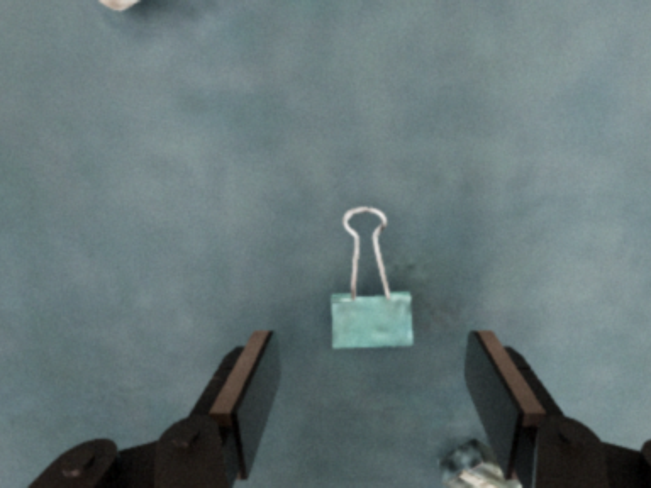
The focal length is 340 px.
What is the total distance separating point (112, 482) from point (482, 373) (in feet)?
0.305

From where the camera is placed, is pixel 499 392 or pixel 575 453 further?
pixel 499 392

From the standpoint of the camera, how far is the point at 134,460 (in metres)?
0.077

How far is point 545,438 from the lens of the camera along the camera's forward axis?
0.067 meters

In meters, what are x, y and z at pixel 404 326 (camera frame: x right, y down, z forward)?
(0.032, 0.034, 0.130)

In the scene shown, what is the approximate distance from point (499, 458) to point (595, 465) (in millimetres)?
29

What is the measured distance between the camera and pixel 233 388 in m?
0.090

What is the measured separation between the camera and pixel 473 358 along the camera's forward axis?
0.345 ft

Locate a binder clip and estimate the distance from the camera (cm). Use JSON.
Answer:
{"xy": [367, 317], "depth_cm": 13.3}

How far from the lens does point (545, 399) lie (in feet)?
0.271

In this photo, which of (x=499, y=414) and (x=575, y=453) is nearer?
(x=575, y=453)

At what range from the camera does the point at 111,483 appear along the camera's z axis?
7.1 centimetres

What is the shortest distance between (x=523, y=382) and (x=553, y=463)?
0.079ft

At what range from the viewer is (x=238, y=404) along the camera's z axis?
85 millimetres

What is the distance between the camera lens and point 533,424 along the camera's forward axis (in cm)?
7.5

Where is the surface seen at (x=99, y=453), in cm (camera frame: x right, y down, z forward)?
(-4.5, 4.3, 7.4)

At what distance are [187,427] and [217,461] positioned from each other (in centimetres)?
1.1

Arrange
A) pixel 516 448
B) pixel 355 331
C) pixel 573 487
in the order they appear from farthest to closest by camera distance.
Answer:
pixel 355 331 → pixel 516 448 → pixel 573 487
